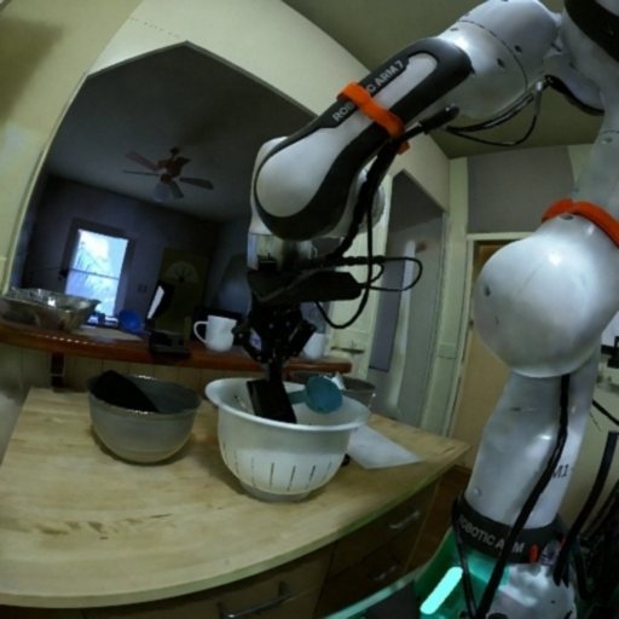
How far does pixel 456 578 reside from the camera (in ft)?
0.59

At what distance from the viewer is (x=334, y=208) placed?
0.808 ft

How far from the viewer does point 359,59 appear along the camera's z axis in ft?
4.42

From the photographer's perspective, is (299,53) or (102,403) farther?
(299,53)

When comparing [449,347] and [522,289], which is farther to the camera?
[449,347]

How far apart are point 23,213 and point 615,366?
155.6 cm

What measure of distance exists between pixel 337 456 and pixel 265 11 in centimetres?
170.9

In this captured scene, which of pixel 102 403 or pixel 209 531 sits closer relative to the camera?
pixel 209 531

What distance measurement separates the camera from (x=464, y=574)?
0.18 m

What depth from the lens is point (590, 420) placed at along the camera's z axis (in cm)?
118.0

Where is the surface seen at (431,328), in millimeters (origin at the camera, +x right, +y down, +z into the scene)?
(917, 141, 2157)

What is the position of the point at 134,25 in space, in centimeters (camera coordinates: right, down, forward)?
(-61.1, -99.2, 59.2)

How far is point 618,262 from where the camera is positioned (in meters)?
0.14

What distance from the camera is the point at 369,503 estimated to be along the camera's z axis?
0.42 metres

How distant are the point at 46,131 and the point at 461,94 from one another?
3.243 feet

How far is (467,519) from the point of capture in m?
0.22

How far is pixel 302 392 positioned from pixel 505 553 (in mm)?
372
